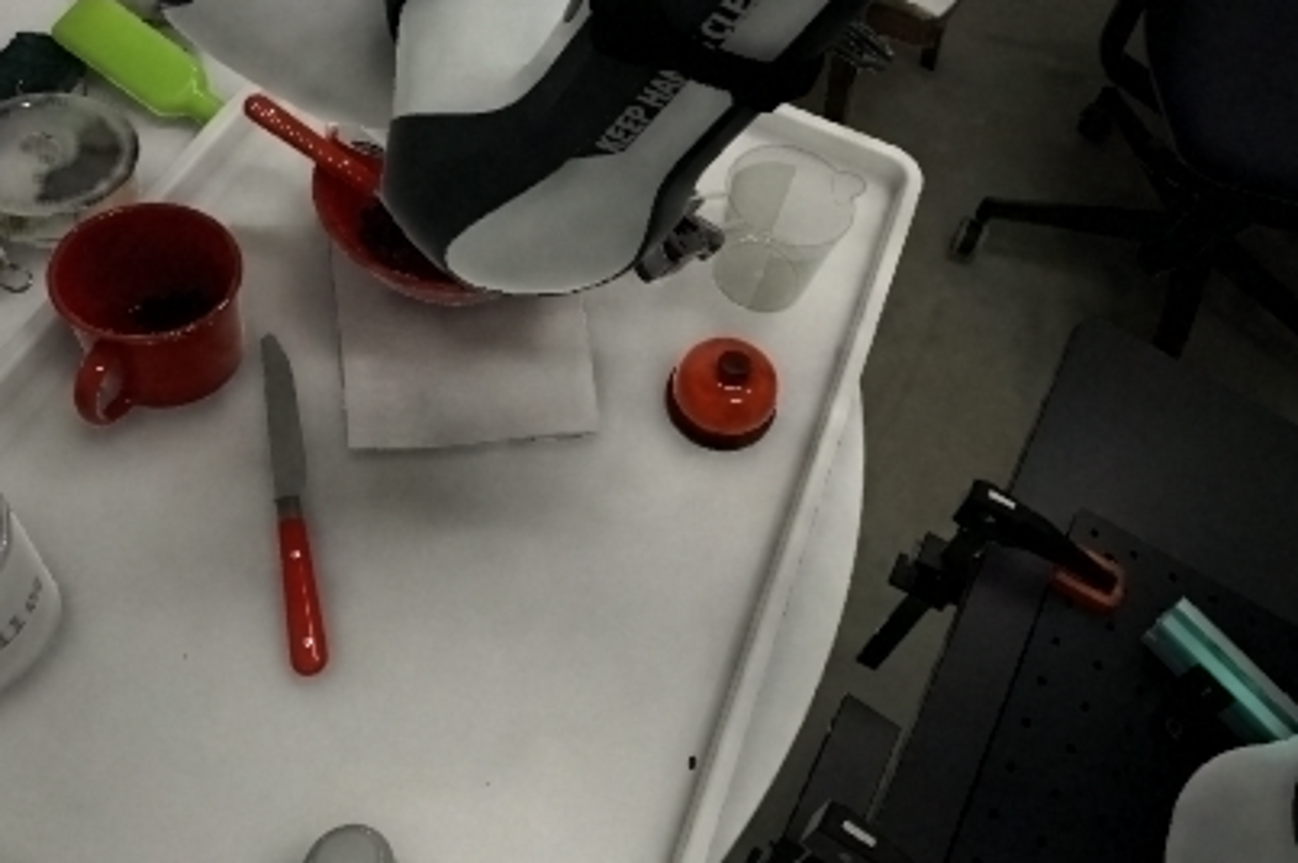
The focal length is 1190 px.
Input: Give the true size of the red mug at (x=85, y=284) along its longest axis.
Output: Around 11.2 cm
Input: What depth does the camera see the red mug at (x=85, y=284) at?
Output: Around 65.0 cm
